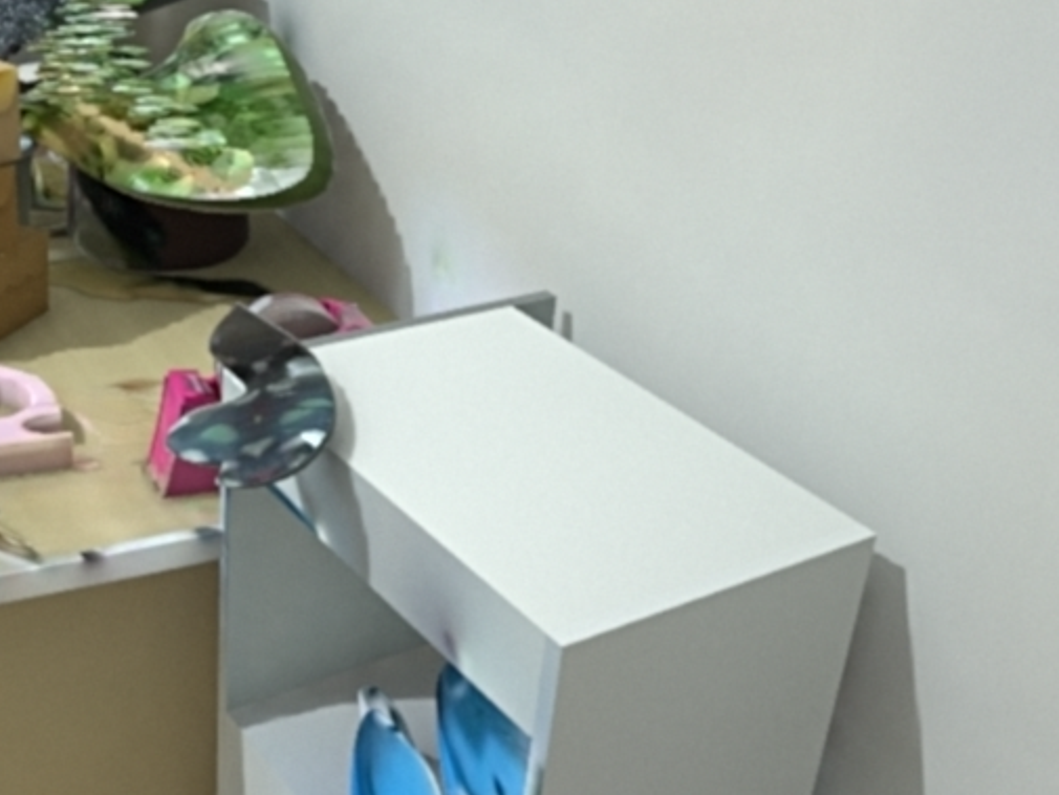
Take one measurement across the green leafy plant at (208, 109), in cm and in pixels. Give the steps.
Actual size ≈ 24.7 cm
Edge pixels: (38, 68), (331, 139)
Apparent size = √((331 - 38)² + (139 - 68)²) = 301 px
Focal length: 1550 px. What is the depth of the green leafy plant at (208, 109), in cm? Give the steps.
Distance = focal length × actual size / apparent size = 1550 × 24.7 / 301 = 127.2 cm
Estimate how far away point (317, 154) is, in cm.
124.2
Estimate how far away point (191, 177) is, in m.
1.234
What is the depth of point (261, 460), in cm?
83.8
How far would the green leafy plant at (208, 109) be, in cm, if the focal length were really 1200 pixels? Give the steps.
Distance = focal length × actual size / apparent size = 1200 × 24.7 / 301 = 98.5 cm
